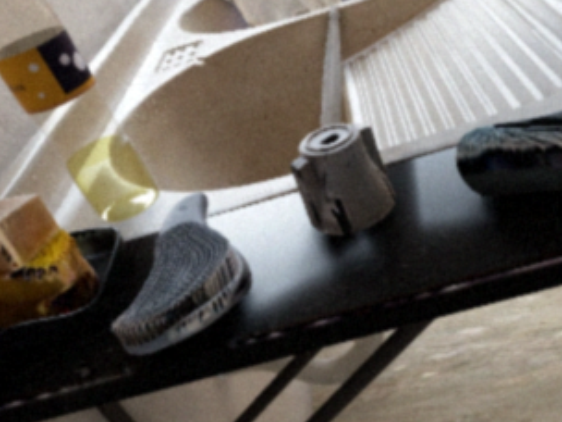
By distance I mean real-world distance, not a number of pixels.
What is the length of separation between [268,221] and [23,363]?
188 mm

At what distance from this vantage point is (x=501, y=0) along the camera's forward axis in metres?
0.737

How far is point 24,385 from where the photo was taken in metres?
0.387

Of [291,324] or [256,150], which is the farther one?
[256,150]

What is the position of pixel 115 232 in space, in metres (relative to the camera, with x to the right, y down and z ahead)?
(-0.123, 0.018, 0.477)

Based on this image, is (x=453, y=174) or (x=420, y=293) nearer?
(x=420, y=293)

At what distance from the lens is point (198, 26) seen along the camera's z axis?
4.135 feet

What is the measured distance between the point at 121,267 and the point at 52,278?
55 mm

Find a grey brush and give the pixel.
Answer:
[196,267]

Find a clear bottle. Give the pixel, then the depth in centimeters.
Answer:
[89, 160], 52.3 centimeters

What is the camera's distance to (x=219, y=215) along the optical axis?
484mm

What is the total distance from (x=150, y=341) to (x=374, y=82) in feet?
1.853

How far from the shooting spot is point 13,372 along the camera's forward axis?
40.3cm

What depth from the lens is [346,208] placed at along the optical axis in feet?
1.291

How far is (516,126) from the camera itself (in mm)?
369

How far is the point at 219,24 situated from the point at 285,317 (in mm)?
1066

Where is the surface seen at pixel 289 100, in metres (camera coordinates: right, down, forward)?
(0.017, -0.169, 0.958)

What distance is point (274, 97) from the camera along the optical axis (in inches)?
37.60

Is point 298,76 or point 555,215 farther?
point 298,76
